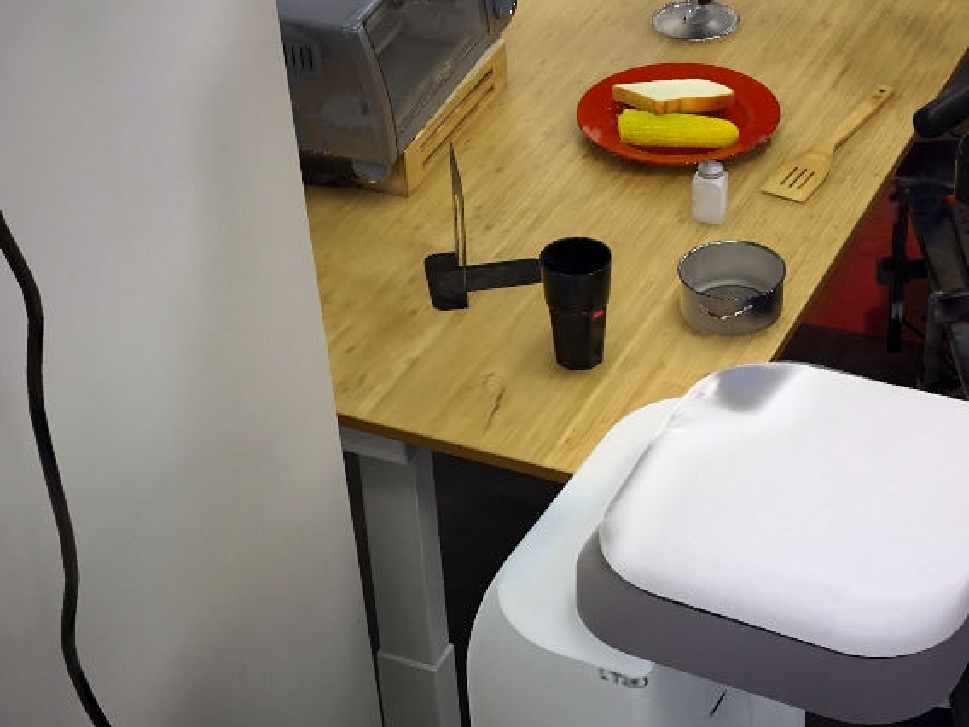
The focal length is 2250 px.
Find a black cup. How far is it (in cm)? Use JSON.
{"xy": [586, 284], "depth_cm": 235.0}
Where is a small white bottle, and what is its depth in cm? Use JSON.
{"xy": [705, 200], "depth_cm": 265.0}
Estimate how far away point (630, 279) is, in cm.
257.3
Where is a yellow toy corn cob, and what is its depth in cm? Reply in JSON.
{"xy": [727, 132], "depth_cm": 278.4}
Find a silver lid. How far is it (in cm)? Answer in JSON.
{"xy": [673, 19], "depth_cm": 308.1}
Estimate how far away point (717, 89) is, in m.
2.855
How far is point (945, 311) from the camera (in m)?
2.629
